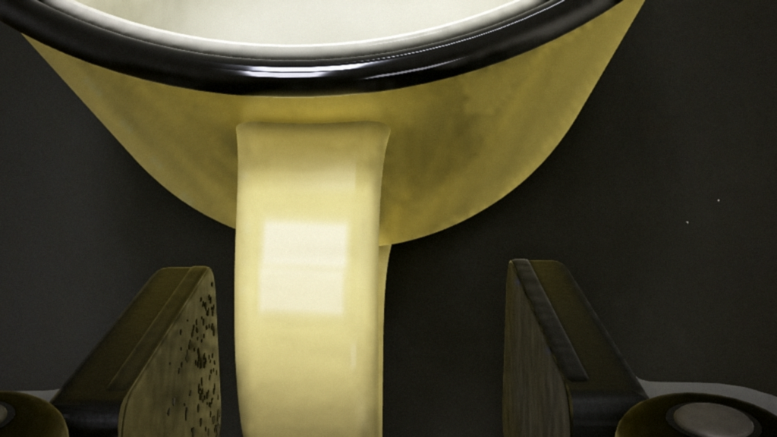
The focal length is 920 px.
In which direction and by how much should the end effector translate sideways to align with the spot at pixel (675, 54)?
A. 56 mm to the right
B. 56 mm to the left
A
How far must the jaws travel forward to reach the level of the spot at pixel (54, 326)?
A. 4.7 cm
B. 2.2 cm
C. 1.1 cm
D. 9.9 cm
A
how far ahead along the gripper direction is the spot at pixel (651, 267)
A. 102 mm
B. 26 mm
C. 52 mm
C
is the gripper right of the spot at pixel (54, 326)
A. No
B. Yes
B
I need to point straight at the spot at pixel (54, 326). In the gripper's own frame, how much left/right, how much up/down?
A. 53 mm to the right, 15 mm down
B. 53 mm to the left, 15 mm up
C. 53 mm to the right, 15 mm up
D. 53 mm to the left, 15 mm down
D
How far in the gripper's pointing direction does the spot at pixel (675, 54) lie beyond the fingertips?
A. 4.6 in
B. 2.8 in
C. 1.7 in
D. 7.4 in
B
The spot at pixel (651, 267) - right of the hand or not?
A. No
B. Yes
B
